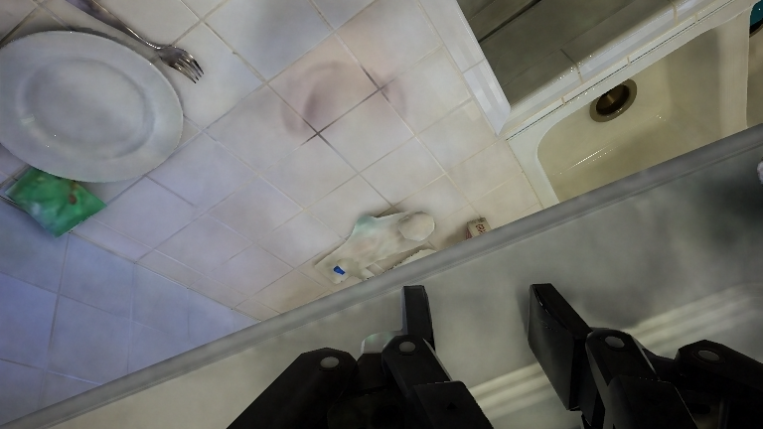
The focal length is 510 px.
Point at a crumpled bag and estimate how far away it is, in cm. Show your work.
Location: (338, 267)
Endpoints: (323, 274), (423, 210)
Span in the image = sqrt((423 - 323)^2 + (274 - 210)^2) = 119 px
Physical span: about 23.1 cm
Distance = focal length * physical span / span in the image = 510 * 23.1 / 119 = 99.0 cm
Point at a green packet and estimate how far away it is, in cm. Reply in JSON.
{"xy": [35, 189], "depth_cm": 67.1}
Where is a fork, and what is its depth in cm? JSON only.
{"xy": [171, 52], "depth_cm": 59.7}
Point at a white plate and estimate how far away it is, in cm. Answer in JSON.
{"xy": [94, 102], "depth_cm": 61.8}
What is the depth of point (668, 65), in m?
1.10
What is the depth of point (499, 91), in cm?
78.1
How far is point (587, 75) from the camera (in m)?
0.81
